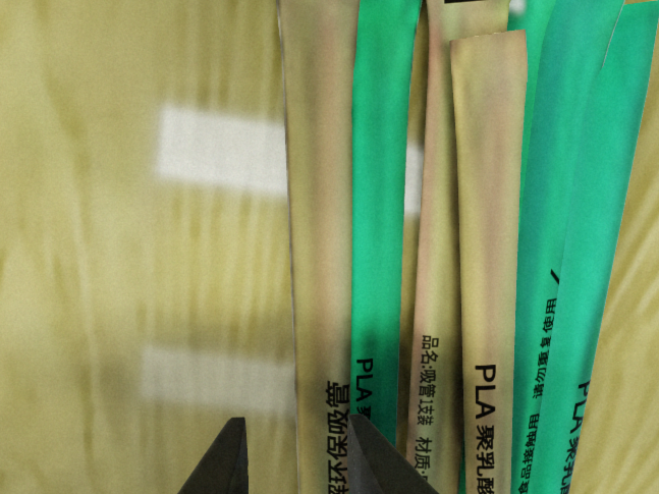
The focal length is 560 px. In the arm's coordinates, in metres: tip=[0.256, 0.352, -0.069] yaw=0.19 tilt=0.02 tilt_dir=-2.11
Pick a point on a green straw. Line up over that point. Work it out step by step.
Green straw: pixel (580, 282)
Spot straight below the gripper: (294, 381)
Error right in the picture ~ 0.058 m
Error up in the picture ~ 0.027 m
Picture right, in the arm's axes = (cos(yaw), sin(yaw)) = (cos(0.19), sin(0.19)) = (0.982, 0.189)
Picture up, in the arm's axes = (-sin(yaw), cos(yaw)) = (-0.189, 0.982)
Move = error right * picture right + error up * picture up = 0.058 * (0.982, 0.189) + 0.027 * (-0.189, 0.982) = (0.052, 0.037) m
New position = tip + move = (0.256, 0.352) + (0.052, 0.037) = (0.308, 0.389) m
Distance to move = sqrt(0.052**2 + 0.037**2) = 0.064 m
Already lined up (within 0.02 m)? 0.064 >= 0.02, so no
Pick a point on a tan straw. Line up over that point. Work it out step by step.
Tan straw: pixel (324, 234)
Spot straight below the gripper: (294, 381)
Error right in the picture ~ 0.007 m
Error up in the picture ~ 0.039 m
Picture right, in the arm's axes = (cos(yaw), sin(yaw)) = (cos(0.19), sin(0.19)) = (0.982, 0.189)
Picture up, in the arm's axes = (-sin(yaw), cos(yaw)) = (-0.189, 0.982)
Move = error right * picture right + error up * picture up = 0.007 * (0.982, 0.189) + 0.039 * (-0.189, 0.982) = (0.000, 0.040) m
New position = tip + move = (0.256, 0.352) + (0.000, 0.040) = (0.256, 0.392) m
Distance to move = sqrt(0.000**2 + 0.040**2) = 0.040 m
Already lined up (within 0.02 m)? 0.040 >= 0.02, so no
